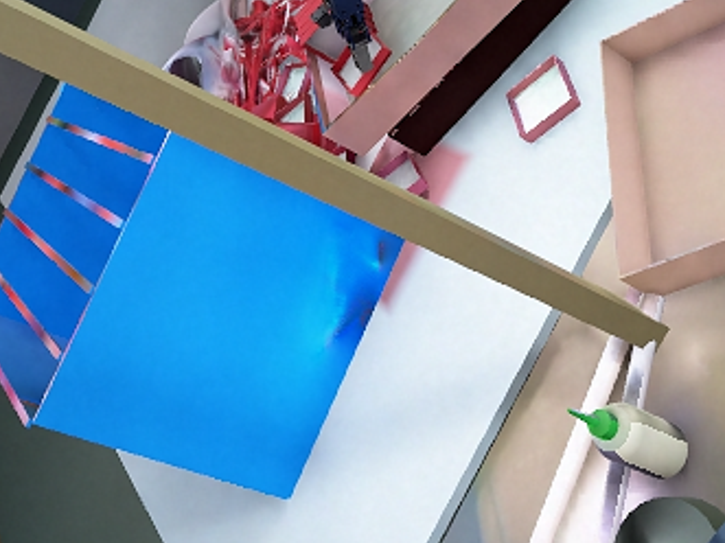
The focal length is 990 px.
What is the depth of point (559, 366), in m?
1.16
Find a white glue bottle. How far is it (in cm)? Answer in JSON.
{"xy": [620, 438], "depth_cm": 95.0}
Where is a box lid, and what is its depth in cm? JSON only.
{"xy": [531, 99], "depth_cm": 138.8}
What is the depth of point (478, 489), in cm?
118.0
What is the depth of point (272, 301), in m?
1.40
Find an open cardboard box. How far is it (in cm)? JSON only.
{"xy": [439, 7], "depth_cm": 149.1}
